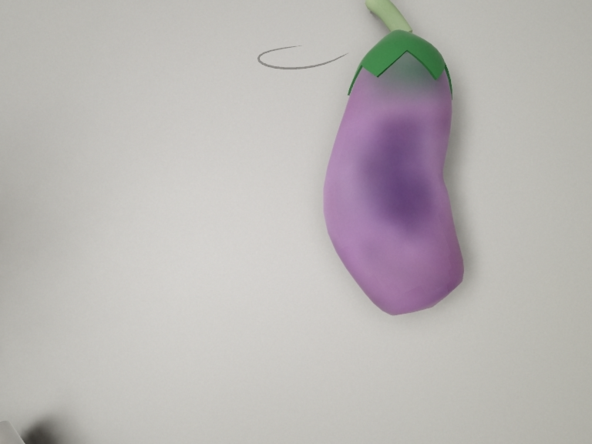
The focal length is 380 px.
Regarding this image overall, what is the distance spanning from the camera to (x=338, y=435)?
0.440ft

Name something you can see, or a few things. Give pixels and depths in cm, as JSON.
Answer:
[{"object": "purple toy eggplant", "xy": [401, 128], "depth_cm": 11.4}]

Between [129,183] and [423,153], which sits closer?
[423,153]

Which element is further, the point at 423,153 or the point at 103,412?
the point at 103,412

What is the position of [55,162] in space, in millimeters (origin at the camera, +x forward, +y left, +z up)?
(159, 102, 25)

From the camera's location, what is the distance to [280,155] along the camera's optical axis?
14.8cm

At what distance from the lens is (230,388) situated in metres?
0.140

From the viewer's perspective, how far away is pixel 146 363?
14.5 centimetres

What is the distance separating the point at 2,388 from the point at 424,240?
17.1 cm

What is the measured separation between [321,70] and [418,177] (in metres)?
0.065

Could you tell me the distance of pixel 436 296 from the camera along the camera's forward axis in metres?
0.112

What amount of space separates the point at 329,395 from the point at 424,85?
11.0 cm

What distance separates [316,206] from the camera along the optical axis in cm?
14.4

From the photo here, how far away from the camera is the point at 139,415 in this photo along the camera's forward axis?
0.143m

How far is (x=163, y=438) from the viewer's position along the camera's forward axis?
0.462 ft

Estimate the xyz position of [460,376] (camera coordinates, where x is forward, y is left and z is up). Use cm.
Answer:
(13.2, -5.8, -5.4)

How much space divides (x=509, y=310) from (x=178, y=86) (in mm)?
153

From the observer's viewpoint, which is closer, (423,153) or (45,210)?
(423,153)
